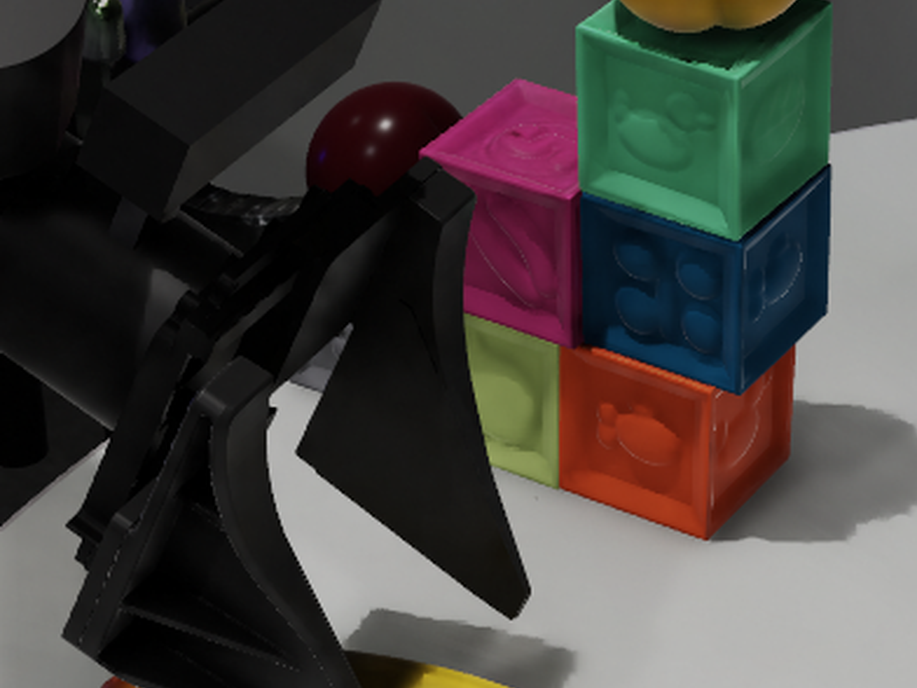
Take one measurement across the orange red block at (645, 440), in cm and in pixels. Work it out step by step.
Actual span ~ 7.4 cm
Endpoints: (559, 440), (790, 442)
Span in pixels = sqrt((790 - 559)**2 + (442 - 440)**2) = 231 px
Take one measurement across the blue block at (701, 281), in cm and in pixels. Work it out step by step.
Actual span ~ 7.6 cm
Endpoints: (582, 285), (827, 278)
Span in pixels = sqrt((827 - 582)**2 + (285 - 278)**2) = 245 px
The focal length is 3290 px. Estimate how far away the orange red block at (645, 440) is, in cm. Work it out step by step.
Depth = focal length * actual span / span in pixels = 3290 * 7.4 / 231 = 105.4 cm
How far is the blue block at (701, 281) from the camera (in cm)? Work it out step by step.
Depth = focal length * actual span / span in pixels = 3290 * 7.6 / 245 = 102.1 cm
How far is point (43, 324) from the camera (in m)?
0.83
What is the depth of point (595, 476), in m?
1.01
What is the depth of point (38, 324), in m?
0.83
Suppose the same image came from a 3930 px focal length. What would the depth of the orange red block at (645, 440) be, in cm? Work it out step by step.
Depth = focal length * actual span / span in pixels = 3930 * 7.4 / 231 = 125.9 cm
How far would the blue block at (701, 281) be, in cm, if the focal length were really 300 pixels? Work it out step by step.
Depth = focal length * actual span / span in pixels = 300 * 7.6 / 245 = 9.3 cm
